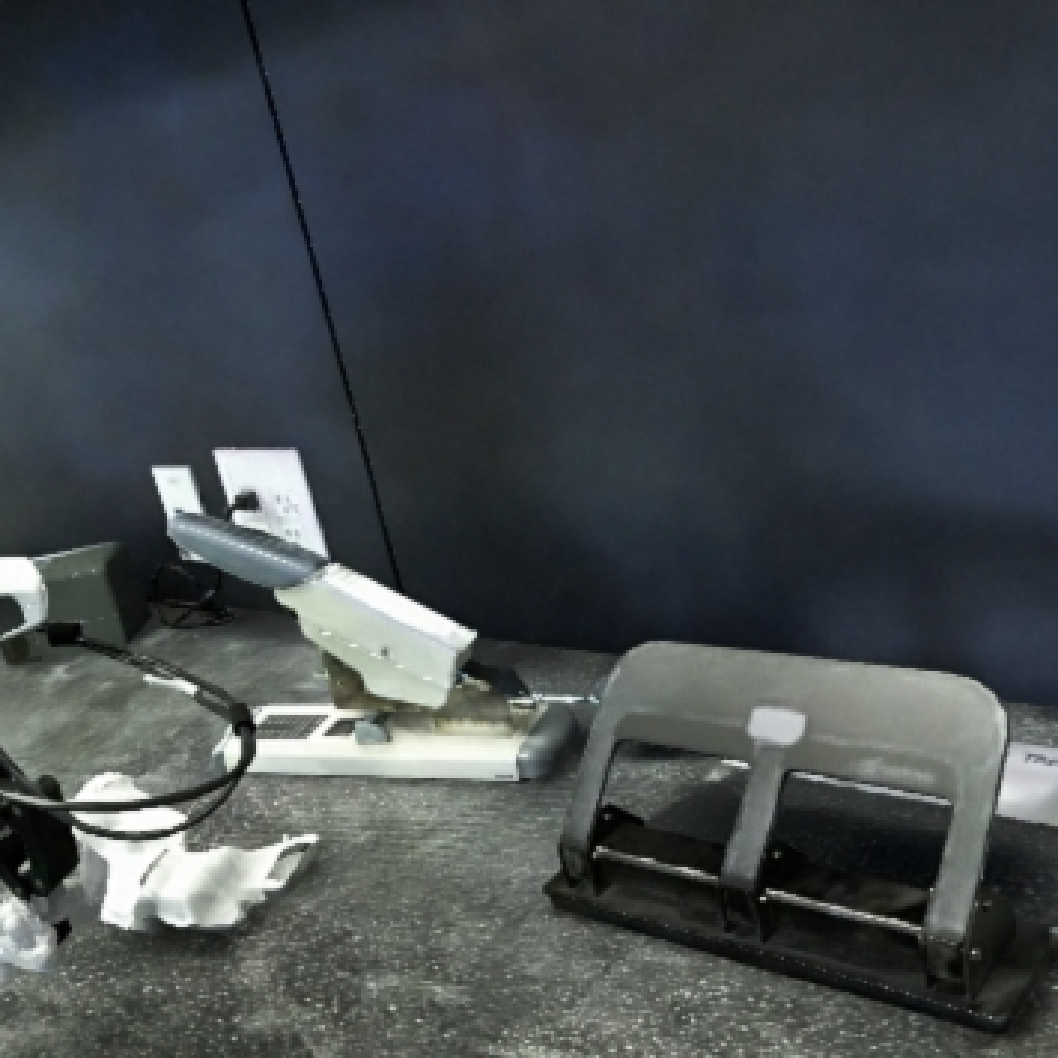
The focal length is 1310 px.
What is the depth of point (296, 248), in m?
1.168
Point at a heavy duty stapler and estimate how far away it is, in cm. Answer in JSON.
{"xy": [377, 728], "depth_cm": 101.3}
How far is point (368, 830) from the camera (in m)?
0.950
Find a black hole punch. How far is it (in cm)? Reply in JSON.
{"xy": [791, 919], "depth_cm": 69.1}
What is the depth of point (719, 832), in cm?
83.1
